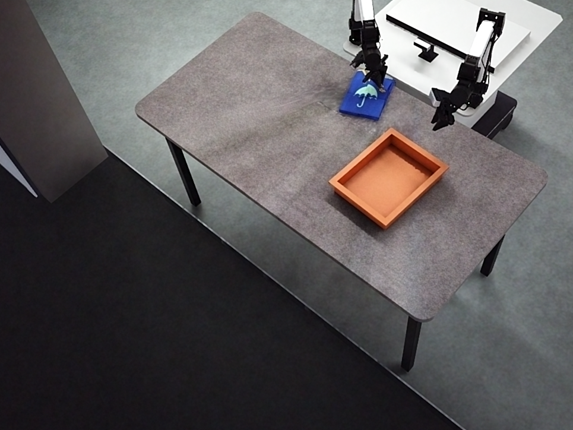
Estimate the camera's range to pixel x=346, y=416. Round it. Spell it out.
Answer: two hundred seventy-five centimetres
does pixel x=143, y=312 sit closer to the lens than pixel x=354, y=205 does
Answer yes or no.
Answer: no
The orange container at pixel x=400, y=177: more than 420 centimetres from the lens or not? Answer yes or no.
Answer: no
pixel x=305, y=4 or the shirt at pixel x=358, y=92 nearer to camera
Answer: the shirt at pixel x=358, y=92
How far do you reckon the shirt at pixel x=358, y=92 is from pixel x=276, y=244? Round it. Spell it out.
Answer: ninety-two centimetres
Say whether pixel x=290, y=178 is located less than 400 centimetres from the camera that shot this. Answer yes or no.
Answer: yes
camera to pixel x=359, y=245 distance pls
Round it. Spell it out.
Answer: two hundred thirty-three centimetres
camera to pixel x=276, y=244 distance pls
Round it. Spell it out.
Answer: three hundred twenty-three centimetres
